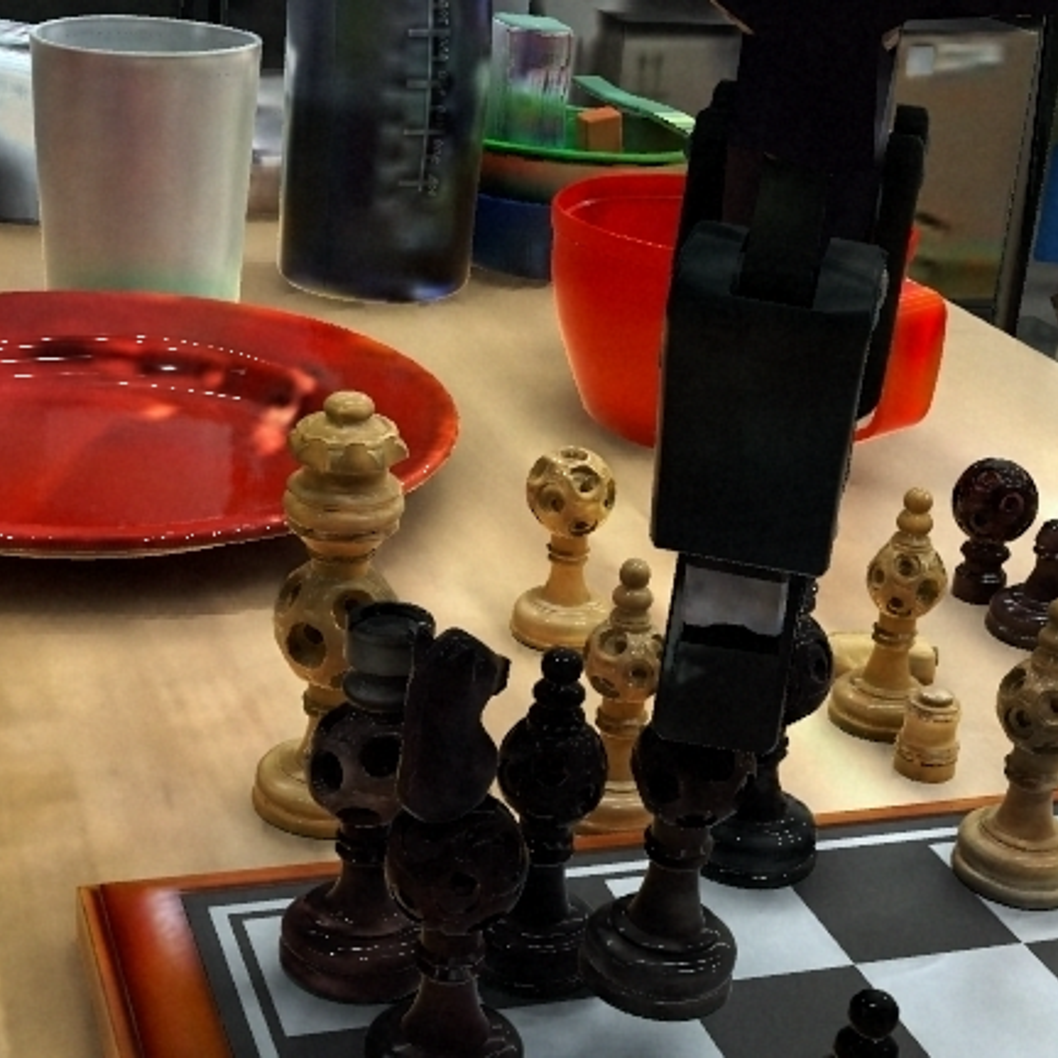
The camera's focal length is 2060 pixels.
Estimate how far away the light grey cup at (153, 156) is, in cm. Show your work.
Real size ≈ 9.0 cm
Opposite edges: (34, 149), (252, 163)
Apparent size = √((252 - 34)² + (163 - 149)²) = 218 px
Distance from the camera = focal length × real size / apparent size = 2060 × 9.0 / 218 = 85.0 cm
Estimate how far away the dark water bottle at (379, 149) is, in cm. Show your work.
Real size ≈ 9.0 cm
Opposite edges: (282, 146), (482, 153)
Apparent size = √((482 - 282)² + (153 - 146)²) = 200 px
Distance from the camera = focal length × real size / apparent size = 2060 × 9.0 / 200 = 92.7 cm
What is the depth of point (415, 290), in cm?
92.2
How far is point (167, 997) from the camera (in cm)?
39.6
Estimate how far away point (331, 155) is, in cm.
90.0
